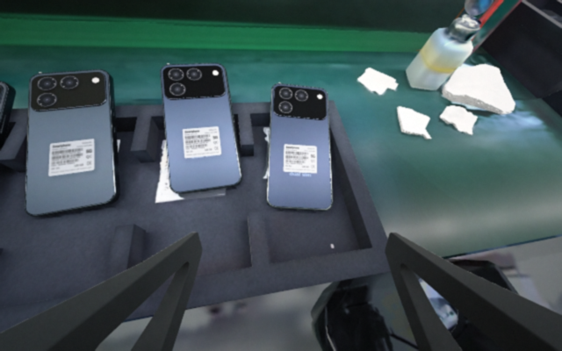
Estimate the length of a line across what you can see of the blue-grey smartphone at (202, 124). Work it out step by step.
Real size ≈ 7.8 cm
Endpoints: (165, 130), (234, 120)
Apparent size = √((234 − 165)² + (130 − 120)²) = 70 px
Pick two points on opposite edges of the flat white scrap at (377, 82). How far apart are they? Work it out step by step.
Real size ≈ 6.4 cm
Endpoints: (361, 75), (395, 90)
Apparent size = √((395 − 361)² + (90 − 75)²) = 37 px
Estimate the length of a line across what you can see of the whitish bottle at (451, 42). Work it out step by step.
Real size ≈ 6.5 cm
Endpoints: (437, 29), (467, 57)
Apparent size = √((467 − 437)² + (57 − 29)²) = 41 px
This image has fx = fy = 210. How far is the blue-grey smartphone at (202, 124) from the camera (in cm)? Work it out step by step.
Distance = focal length × real size ÷ apparent size = 210 × 7.8 ÷ 70 = 23.4 cm
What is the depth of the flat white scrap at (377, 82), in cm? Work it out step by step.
Distance = focal length × real size ÷ apparent size = 210 × 6.4 ÷ 37 = 36.3 cm
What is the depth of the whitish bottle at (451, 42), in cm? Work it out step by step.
Distance = focal length × real size ÷ apparent size = 210 × 6.5 ÷ 41 = 33.3 cm
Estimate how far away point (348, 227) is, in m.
0.23
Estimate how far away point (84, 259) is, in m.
0.19
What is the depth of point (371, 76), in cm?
37.9
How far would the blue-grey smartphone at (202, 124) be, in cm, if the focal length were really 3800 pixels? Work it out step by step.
Distance = focal length × real size ÷ apparent size = 3800 × 7.8 ÷ 70 = 423.4 cm
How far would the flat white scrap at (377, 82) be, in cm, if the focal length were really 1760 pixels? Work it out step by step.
Distance = focal length × real size ÷ apparent size = 1760 × 6.4 ÷ 37 = 304.4 cm
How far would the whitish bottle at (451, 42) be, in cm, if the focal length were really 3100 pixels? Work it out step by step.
Distance = focal length × real size ÷ apparent size = 3100 × 6.5 ÷ 41 = 491.5 cm
